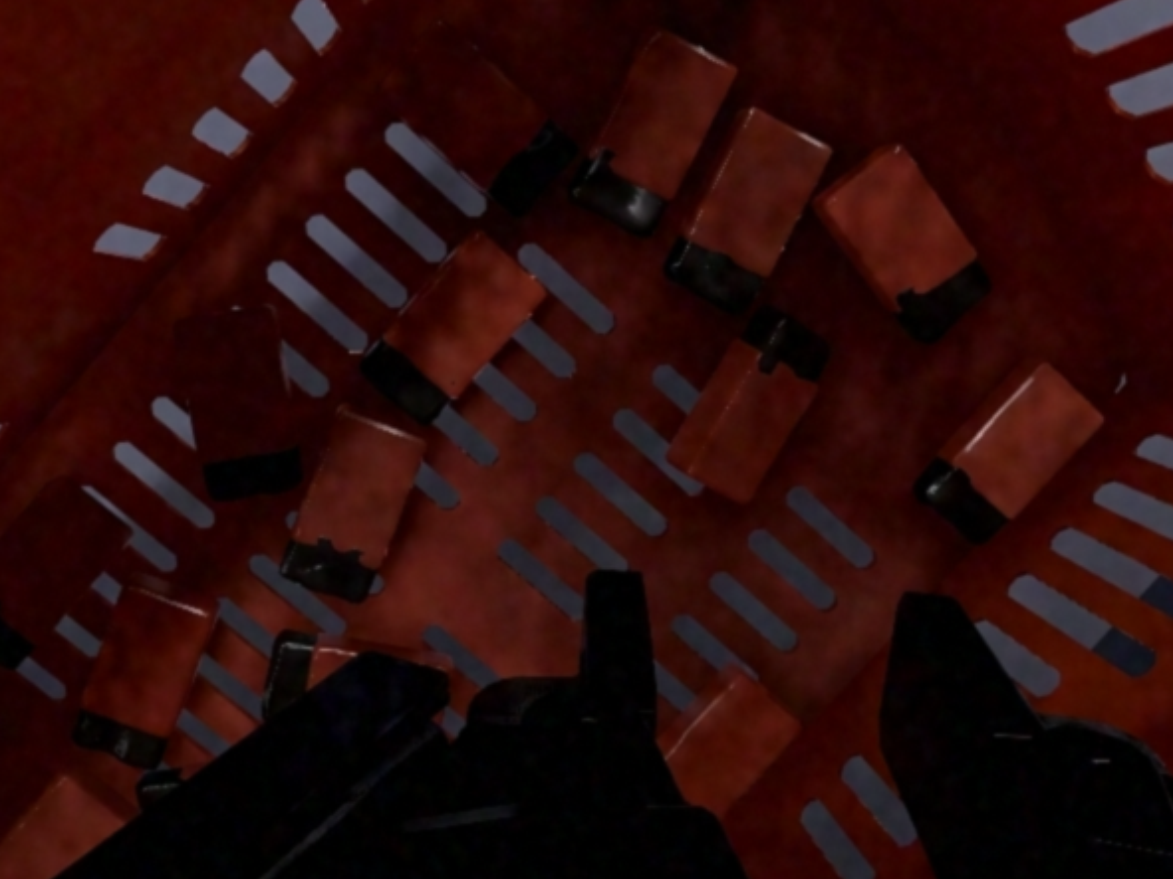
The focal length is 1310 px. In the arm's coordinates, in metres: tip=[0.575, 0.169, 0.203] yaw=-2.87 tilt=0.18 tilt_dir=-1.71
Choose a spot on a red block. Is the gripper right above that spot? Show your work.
Red block: pixel (665, 137)
Going straight down, the gripper lands at: (622, 472)
Offset right in the picture ≈ 0.002 m
Offset up in the picture ≈ 0.078 m
Picture right, in the arm's axes = (cos(yaw), sin(yaw)) = (cos(-2.87), sin(-2.87)) = (-0.963, -0.268)
Picture up, in the arm's axes = (-sin(yaw), cos(yaw)) = (0.268, -0.963)
Move = offset right × picture right + offset up × picture up = 0.002 × (-0.963, -0.268) + 0.078 × (0.268, -0.963) = (0.019, -0.076) m
New position = tip + move = (0.575, 0.169) + (0.019, -0.076) = (0.594, 0.093) m
Length of the move = √(0.019² + (-0.076)²) = 0.078 m
Lined up (within 0.02 m)? 0.078 ≥ 0.02, so no
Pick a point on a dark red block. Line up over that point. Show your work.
Dark red block: pixel (507, 135)
Going straight down, the gripper lands at: (622, 472)
Offset right in the picture ≈ -0.033 m
Offset up in the picture ≈ 0.076 m
Picture right, in the arm's axes = (cos(yaw), sin(yaw)) = (cos(-2.87), sin(-2.87)) = (-0.963, -0.268)
Picture up, in the arm's axes = (-sin(yaw), cos(yaw)) = (0.268, -0.963)
Move = offset right × picture right + offset up × picture up = -0.033 × (-0.963, -0.268) + 0.076 × (0.268, -0.963) = (0.052, -0.064) m
New position = tip + move = (0.575, 0.169) + (0.052, -0.064) = (0.627, 0.105) m
Length of the move = √(0.052² + (-0.064)²) = 0.082 m
Lined up before the move (within 0.02 m)? 0.082 ≥ 0.02, so no
